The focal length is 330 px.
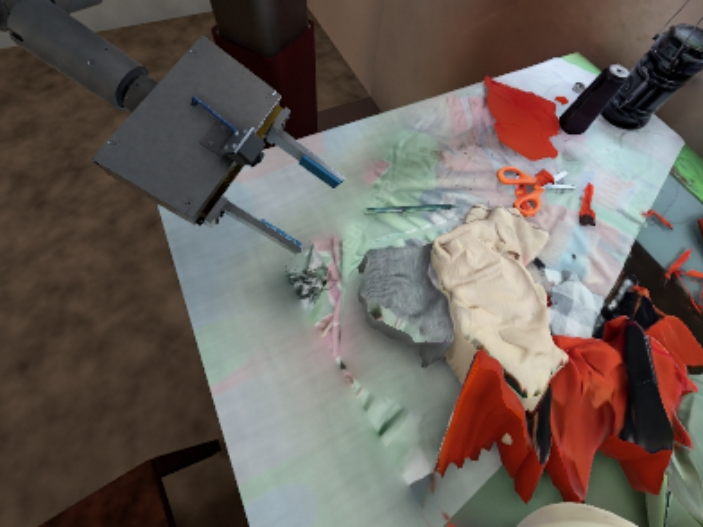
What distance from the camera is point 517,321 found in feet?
1.235

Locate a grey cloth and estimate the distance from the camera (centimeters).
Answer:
(404,312), 39.0 centimeters

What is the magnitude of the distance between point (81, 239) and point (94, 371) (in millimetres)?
521

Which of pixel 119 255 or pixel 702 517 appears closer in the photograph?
pixel 702 517

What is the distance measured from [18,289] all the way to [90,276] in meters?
0.230

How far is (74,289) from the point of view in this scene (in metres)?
1.220

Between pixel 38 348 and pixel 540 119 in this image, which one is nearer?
pixel 540 119

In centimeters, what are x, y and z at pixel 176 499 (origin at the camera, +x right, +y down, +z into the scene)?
(-50.1, 67.1, 101.2)

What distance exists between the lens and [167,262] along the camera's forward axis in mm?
1282

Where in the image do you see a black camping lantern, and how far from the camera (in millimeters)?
(685,52), 472 millimeters

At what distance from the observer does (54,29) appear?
0.244 meters

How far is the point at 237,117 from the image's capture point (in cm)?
29.2

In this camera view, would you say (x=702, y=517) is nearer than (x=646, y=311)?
Yes

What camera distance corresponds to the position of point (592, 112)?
1.729 feet

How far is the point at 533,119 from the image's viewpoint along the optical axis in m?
0.575

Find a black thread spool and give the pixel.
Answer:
[571,119]

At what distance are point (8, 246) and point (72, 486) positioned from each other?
89.6 cm

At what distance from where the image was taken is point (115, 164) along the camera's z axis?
25.7 centimetres

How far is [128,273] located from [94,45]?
120.0 cm

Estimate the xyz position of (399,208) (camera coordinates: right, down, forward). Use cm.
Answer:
(7.1, -8.3, 48.1)
